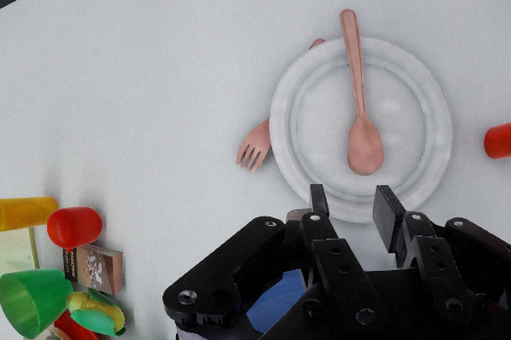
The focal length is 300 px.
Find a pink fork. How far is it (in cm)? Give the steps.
Position in the image: (256, 137)
Edges: (246, 137), (269, 148)
Size in pixels = √((269 − 246)² + (148 − 137)²) = 25 px
Actual size ≈ 2.3 cm
Distance = focal length × actual size / size in pixels = 300 × 2.3 / 25 = 27.6 cm
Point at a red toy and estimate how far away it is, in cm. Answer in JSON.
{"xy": [69, 234], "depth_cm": 22.9}
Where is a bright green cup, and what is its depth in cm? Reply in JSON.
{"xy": [42, 299], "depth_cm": 21.6}
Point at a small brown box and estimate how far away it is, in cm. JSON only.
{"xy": [108, 279], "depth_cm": 26.3}
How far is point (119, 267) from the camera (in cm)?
27.6
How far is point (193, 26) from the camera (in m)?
0.29
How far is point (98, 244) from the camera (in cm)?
28.4
